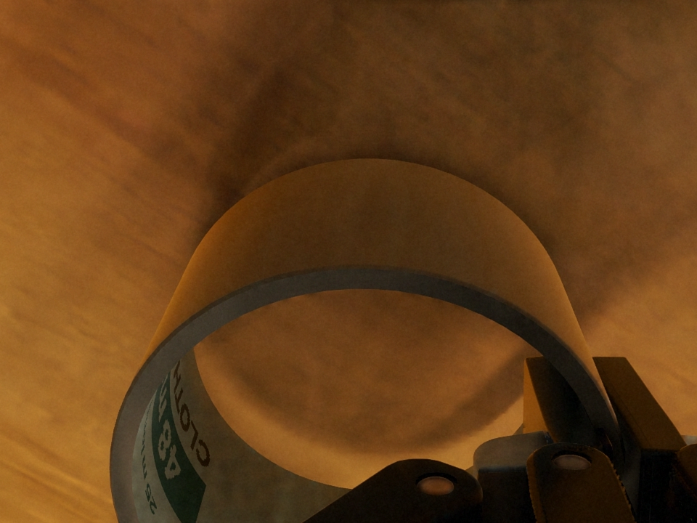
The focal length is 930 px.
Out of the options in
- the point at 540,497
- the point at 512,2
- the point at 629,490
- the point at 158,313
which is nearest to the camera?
the point at 540,497

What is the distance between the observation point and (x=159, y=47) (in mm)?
178

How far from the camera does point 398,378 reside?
20.5cm

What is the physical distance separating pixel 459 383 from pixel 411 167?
6.0cm

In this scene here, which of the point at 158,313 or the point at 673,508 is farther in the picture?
the point at 158,313

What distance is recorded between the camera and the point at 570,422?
0.139 m

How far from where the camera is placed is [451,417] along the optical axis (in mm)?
209

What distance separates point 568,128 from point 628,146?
0.013 meters

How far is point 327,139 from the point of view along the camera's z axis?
7.25 inches

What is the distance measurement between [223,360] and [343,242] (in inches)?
3.16

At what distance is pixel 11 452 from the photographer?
0.708 feet

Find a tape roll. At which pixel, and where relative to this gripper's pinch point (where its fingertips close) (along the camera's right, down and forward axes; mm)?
[167,468], offset (-71, 9, -8)

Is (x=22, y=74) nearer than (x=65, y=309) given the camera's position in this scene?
Yes

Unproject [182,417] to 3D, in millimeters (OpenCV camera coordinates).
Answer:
(-31, 29, 173)

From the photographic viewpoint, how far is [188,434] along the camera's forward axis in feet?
0.570

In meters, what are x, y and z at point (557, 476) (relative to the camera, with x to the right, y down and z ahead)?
(0.026, 0.027, 0.118)

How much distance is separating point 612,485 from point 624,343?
3.51 inches

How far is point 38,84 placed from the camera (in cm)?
18.1
